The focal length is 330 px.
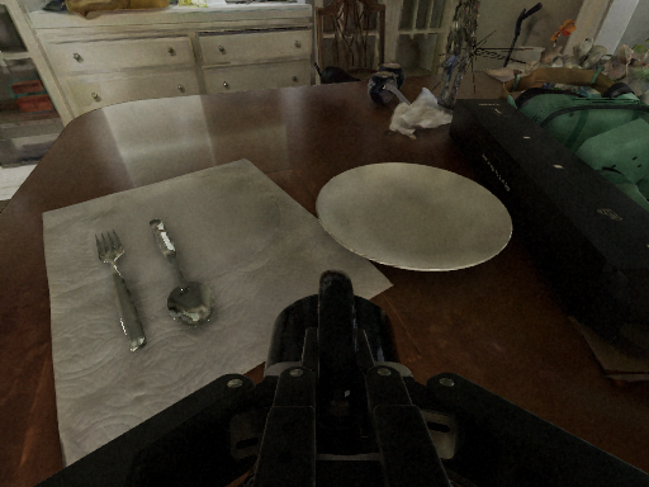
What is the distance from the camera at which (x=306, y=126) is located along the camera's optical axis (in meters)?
0.671

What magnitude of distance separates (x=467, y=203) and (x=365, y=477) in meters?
0.399

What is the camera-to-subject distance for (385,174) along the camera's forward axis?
46.6cm

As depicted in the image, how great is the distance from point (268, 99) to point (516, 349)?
0.752 meters

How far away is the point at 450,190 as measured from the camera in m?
0.439

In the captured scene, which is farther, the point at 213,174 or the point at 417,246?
the point at 213,174

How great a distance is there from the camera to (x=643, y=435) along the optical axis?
8.83 inches

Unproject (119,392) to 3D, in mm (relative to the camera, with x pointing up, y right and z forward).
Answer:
(-109, -150, 244)

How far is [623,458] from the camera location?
0.214 metres

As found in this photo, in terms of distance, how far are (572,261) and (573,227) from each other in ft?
0.102

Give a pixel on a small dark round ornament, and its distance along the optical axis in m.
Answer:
(374, 84), 0.759 m

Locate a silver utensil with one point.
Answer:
(198, 303)

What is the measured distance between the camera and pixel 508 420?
0.084 m

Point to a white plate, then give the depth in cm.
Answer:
(368, 199), 43.8 cm

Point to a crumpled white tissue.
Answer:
(417, 112)

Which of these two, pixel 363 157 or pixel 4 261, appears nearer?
pixel 4 261

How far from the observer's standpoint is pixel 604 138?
39.2 centimetres

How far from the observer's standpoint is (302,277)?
338 millimetres

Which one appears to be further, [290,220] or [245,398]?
[290,220]

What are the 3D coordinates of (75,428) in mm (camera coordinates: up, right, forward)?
(-124, -167, 223)

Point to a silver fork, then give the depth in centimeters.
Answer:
[131, 329], 28.4 centimeters

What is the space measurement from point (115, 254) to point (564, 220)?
454 mm
